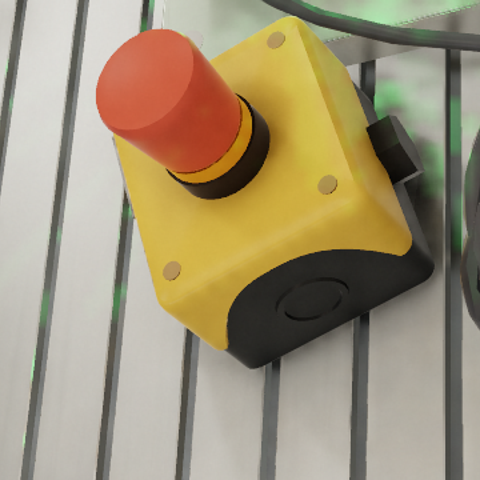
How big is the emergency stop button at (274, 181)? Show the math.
Physical size ≈ 9.1 cm
Opposite edges: (232, 46), (322, 335)
Apparent size = sqrt((322 - 232)^2 + (335 - 46)^2) = 303 px
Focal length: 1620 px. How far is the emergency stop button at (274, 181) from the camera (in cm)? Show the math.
Distance from the camera = focal length * physical size / apparent size = 1620 * 9.1 / 303 = 48.7 cm
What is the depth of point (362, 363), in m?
0.492
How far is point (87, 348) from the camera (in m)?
0.541
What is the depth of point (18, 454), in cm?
53.7
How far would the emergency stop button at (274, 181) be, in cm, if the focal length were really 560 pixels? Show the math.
Distance from the camera = focal length * physical size / apparent size = 560 * 9.1 / 303 = 16.8 cm
